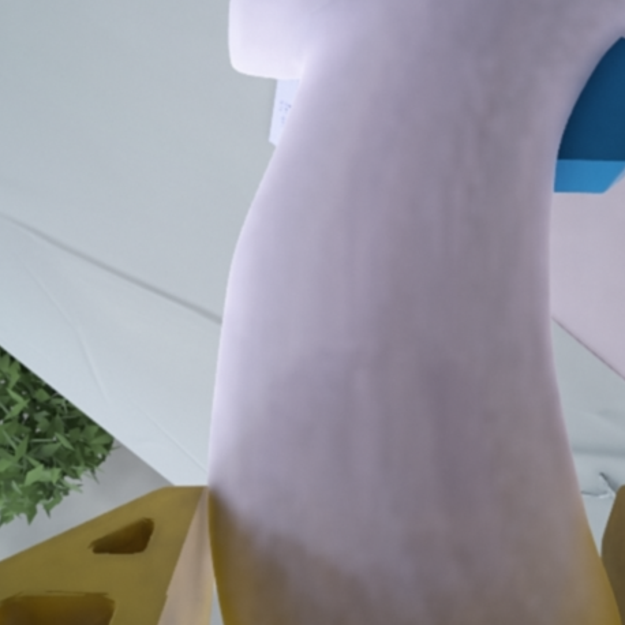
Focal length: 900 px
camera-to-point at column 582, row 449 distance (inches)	27.5
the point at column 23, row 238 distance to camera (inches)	46.2
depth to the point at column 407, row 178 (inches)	4.0
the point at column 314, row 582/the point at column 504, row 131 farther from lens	point at column 504, row 131
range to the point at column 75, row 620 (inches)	3.2
